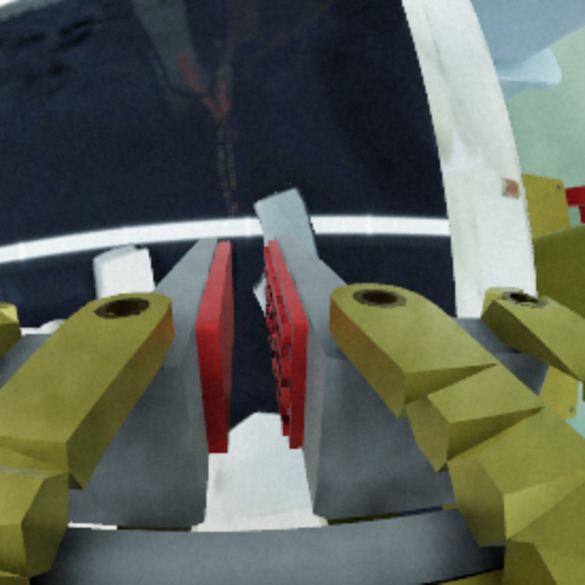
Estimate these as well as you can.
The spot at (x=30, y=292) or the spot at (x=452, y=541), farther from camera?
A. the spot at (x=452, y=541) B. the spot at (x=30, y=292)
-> B
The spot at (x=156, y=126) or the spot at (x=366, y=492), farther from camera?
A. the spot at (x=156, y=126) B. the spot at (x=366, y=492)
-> A
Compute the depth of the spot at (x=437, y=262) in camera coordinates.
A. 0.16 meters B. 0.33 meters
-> A
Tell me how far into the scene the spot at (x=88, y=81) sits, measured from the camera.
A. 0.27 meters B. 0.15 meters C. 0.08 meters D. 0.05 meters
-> B
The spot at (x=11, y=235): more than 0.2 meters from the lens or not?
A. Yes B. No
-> B
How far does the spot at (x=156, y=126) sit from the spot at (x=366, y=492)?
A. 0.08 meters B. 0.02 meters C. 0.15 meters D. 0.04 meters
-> C
